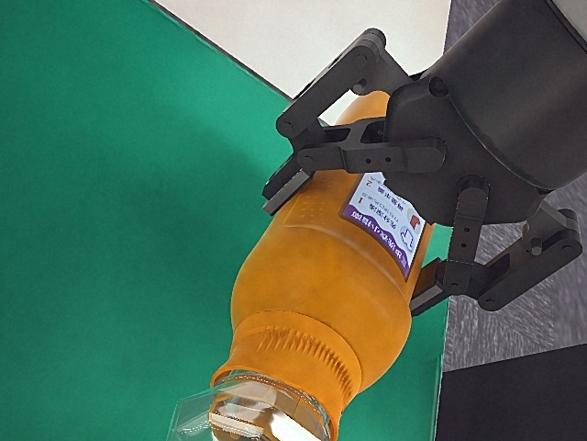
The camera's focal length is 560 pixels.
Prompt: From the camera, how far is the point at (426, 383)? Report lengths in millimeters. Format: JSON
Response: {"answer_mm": 486}

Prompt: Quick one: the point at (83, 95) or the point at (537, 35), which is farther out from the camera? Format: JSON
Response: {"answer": "point at (83, 95)"}

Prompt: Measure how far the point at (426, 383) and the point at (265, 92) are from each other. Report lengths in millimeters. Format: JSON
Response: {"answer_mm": 294}

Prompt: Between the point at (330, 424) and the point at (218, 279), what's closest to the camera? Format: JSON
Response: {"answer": "point at (330, 424)"}

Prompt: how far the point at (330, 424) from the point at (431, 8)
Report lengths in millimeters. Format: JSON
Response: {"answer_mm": 656}

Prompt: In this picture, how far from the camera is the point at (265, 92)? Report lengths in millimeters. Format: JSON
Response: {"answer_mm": 504}

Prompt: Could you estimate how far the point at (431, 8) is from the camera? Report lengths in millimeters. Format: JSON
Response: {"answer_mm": 738}

